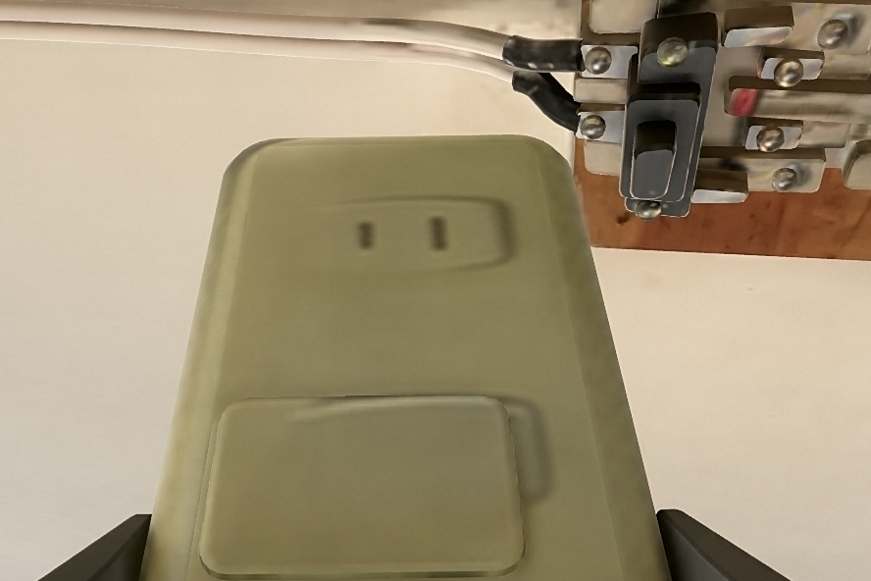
(1) how much the gripper must go left-right, up-down and front-back for touching the black switch handle at (668, 134), in cm? Digits only. Positive means right and up and forward.
Solution: (6, 3, 9)
